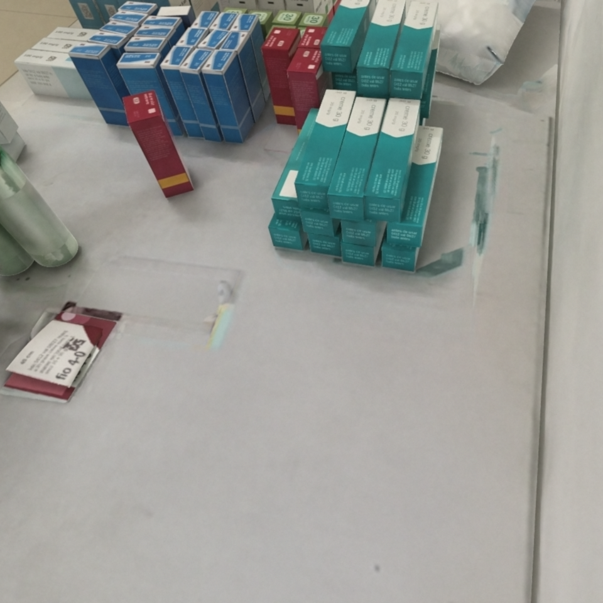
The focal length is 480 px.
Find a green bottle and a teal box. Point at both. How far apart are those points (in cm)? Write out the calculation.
Green bottle: at (46, 228), depth ≈ 47.6 cm
Teal box: at (395, 183), depth ≈ 44.0 cm
Difference across the image ≈ 34.6 cm
Depth difference = 47.6 − 44.0 = 3.6 cm
Distance = √(difference across the image² + depth difference²) = √(34.6² + 3.6²) = 34.8 cm
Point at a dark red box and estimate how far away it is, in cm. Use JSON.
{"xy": [162, 141], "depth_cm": 51.4}
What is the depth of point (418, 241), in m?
0.467
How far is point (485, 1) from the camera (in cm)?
63.3
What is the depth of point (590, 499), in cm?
27.6
